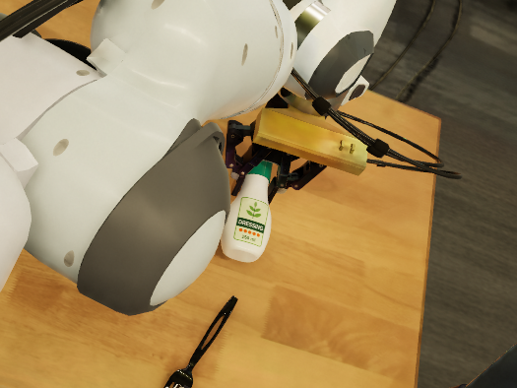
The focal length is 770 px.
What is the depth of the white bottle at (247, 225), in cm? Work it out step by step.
Real size ≈ 11.5 cm
Edge pixels: (237, 260), (263, 176)
Apparent size = √((263 − 237)² + (260 − 176)²) = 88 px
Depth = focal length × real size ÷ apparent size = 770 × 11.5 ÷ 88 = 100.6 cm
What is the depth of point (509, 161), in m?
2.33
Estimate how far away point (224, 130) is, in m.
1.13
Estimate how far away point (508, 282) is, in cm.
213.0
